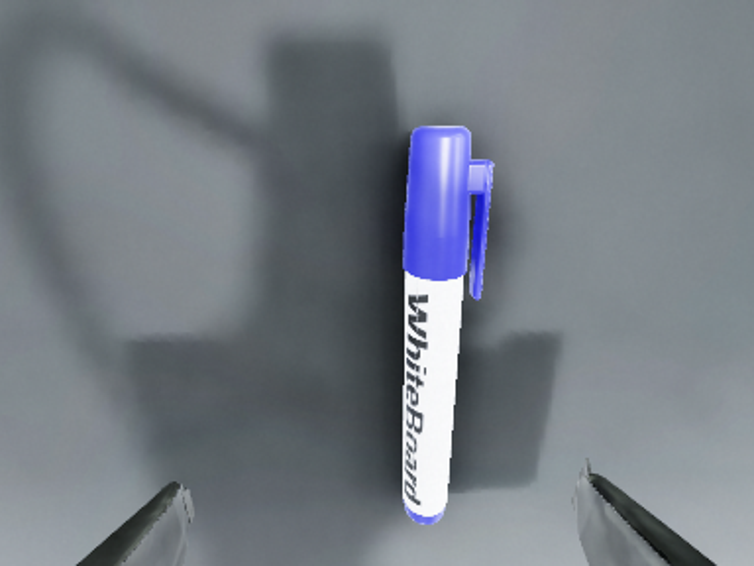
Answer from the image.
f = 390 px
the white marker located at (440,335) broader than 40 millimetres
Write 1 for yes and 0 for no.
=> 0
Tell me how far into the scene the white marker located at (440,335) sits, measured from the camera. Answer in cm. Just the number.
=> 10.8
